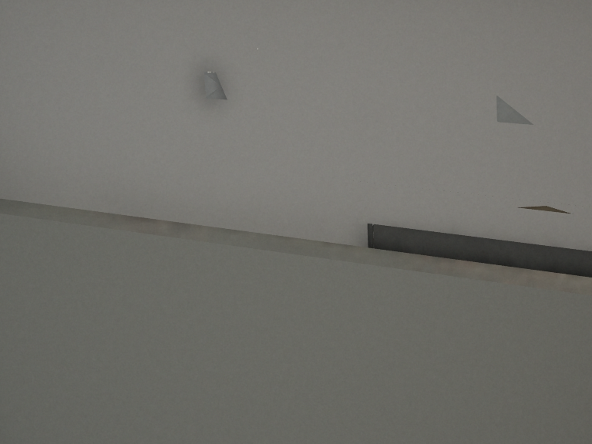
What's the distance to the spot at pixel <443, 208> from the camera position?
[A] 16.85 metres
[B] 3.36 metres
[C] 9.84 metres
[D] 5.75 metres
[B] 3.36 metres
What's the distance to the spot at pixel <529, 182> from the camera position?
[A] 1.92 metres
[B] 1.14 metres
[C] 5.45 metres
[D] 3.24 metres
[D] 3.24 metres
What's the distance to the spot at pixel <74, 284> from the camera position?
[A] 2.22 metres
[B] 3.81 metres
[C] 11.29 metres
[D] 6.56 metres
[B] 3.81 metres
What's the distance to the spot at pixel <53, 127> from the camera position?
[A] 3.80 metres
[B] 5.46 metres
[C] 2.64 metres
[A] 3.80 metres
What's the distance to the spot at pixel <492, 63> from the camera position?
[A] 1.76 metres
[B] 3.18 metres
[B] 3.18 metres
